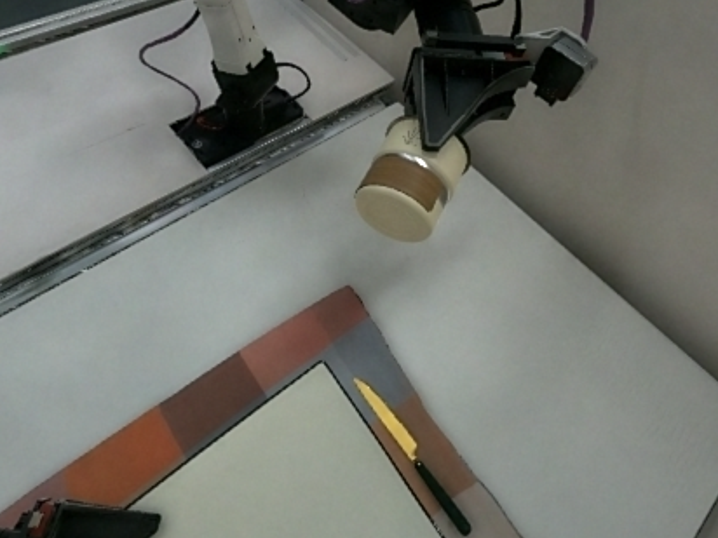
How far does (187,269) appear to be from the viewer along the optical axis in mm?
645

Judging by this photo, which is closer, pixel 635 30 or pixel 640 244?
pixel 635 30

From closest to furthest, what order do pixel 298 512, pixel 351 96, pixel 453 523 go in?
pixel 298 512 → pixel 453 523 → pixel 351 96

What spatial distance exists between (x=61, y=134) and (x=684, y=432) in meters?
0.986

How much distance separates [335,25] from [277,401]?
0.749 meters

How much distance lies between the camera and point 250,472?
47.2cm

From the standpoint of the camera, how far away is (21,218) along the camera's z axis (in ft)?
2.103

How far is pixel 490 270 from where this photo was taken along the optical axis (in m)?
0.693

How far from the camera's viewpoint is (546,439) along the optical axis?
1.992ft

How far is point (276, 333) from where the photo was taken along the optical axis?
619mm

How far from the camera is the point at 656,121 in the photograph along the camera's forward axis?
0.516 m

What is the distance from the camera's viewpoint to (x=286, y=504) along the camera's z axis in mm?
467

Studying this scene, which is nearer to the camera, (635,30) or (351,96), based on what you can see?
(635,30)

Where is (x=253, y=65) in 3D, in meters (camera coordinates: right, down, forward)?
(-0.148, -0.290, 0.593)

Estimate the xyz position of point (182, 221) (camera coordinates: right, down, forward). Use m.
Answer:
(-0.263, -0.079, 0.672)

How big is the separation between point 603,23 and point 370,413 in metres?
0.538

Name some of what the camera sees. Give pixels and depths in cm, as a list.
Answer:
- knife [361,385]: 60.4 cm
- cream cup [413,188]: 33.0 cm
- white square plate [338,530]: 46.4 cm

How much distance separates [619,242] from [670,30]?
1.021 ft
